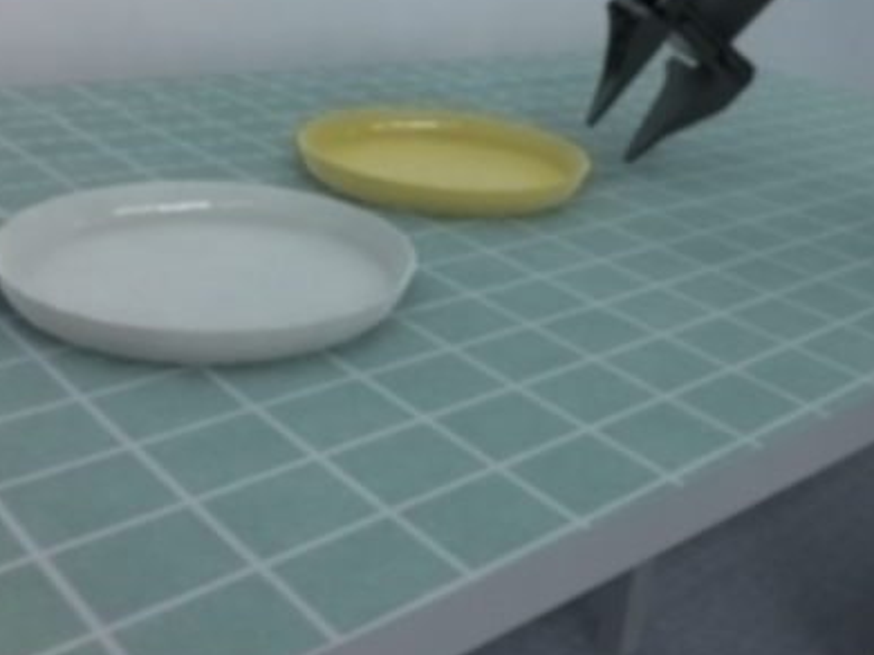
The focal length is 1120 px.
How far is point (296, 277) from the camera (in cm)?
51.8
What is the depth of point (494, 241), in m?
0.60
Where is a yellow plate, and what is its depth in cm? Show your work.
Location: (482, 160)
Opposite edges: (300, 149), (584, 175)
Apparent span = sqrt((584 - 300)^2 + (175 - 149)^2) = 285 px
True span: about 18.0 cm
Depth = focal length * true span / apparent span = 1120 * 18.0 / 285 = 70.7 cm
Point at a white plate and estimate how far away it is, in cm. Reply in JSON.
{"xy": [72, 250], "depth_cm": 52.0}
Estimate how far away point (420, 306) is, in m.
0.51
